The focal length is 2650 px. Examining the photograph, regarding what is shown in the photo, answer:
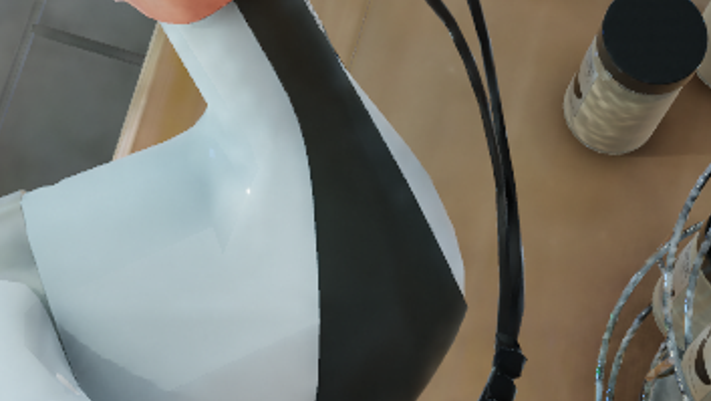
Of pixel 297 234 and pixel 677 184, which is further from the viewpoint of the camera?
pixel 677 184

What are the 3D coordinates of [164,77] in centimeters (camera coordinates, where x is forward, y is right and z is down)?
(114.7, -8.3, -5.3)

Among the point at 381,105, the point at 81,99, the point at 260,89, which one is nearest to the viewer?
the point at 260,89

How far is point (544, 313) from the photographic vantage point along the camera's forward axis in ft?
3.717

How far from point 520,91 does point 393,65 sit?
0.187 ft

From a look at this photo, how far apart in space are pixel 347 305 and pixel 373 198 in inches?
1.21

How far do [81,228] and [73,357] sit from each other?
0.123 feet

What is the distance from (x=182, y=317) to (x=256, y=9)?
3.50 inches

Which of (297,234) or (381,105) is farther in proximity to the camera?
(381,105)

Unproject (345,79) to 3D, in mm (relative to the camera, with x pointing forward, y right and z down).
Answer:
(742, -3, -34)

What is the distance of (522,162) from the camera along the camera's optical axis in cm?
115.4

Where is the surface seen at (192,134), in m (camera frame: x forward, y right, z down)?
(0.770, -0.047, -0.019)

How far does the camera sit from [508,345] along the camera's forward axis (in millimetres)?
905

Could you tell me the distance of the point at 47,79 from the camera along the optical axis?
2074mm

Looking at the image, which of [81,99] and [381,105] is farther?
[81,99]

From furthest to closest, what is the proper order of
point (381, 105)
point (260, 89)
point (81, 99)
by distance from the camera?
point (81, 99), point (381, 105), point (260, 89)

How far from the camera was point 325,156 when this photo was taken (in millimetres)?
735

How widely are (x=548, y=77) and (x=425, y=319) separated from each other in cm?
43.0

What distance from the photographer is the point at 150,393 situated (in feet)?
2.428

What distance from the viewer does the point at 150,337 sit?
29.00 inches

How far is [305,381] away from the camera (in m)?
0.749

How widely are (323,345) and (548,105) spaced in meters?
0.439

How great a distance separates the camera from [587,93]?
1.121m
